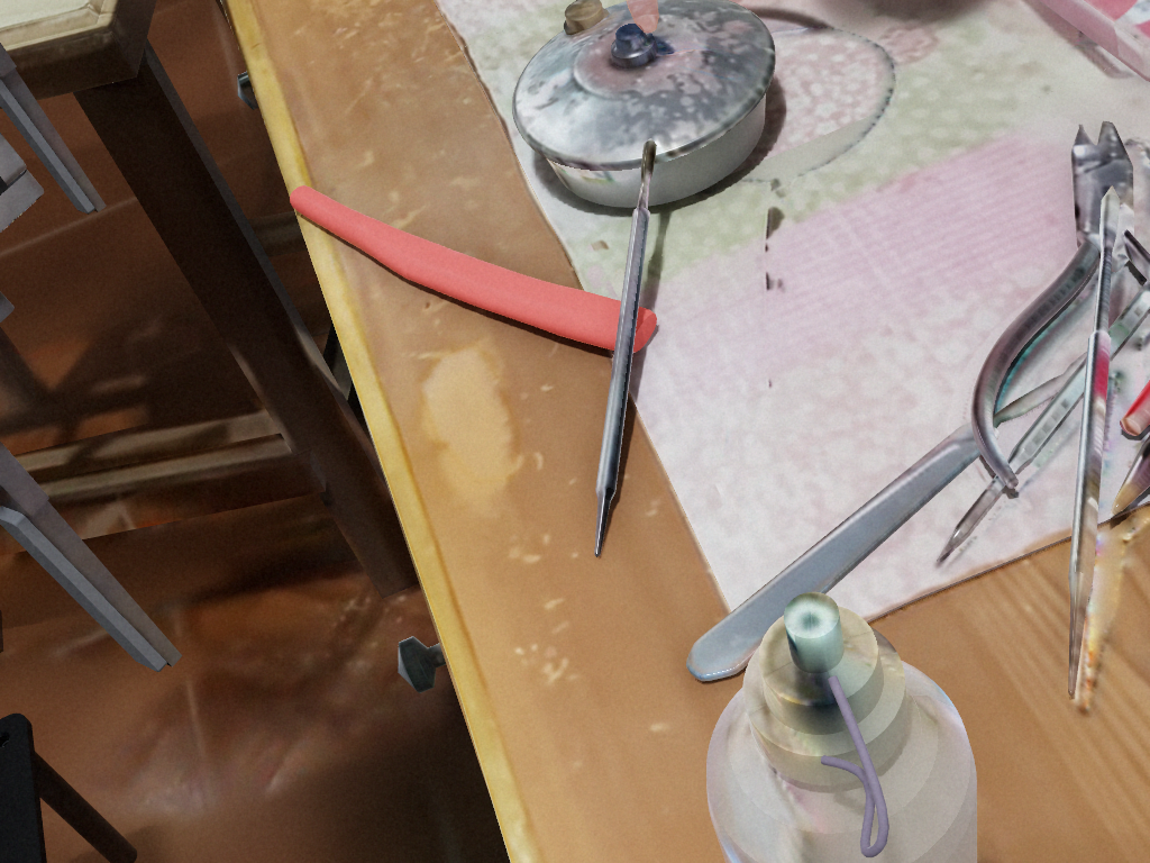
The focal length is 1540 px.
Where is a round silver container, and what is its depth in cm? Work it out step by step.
Position in the image: (590, 84)
Opposite edges: (512, 103), (764, 103)
Apparent size = 764 - 512 = 252 px
True size: about 8.7 cm
Depth = focal length * true size / apparent size = 1540 * 8.7 / 252 = 53.2 cm
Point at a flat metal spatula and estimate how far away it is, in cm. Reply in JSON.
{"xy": [873, 519], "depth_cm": 41.1}
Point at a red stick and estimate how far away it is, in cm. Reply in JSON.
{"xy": [598, 320], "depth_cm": 47.7}
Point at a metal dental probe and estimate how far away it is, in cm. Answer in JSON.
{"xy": [603, 489], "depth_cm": 43.7}
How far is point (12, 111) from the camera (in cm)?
50.9
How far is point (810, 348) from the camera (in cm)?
46.0
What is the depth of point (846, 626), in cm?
26.1
